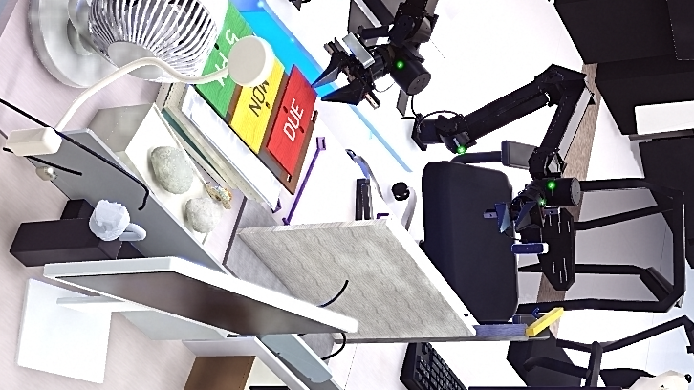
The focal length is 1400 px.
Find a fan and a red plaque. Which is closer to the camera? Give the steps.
Fan: at (63, 18), depth ≈ 223.1 cm
Red plaque: at (291, 143), depth ≈ 263.9 cm
Comparison: 223.1 < 263.9
Answer: fan
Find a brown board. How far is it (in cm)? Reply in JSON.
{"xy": [293, 182], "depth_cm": 265.3}
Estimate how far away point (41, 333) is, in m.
2.18
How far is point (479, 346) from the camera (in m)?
3.57
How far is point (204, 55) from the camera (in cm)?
217.9
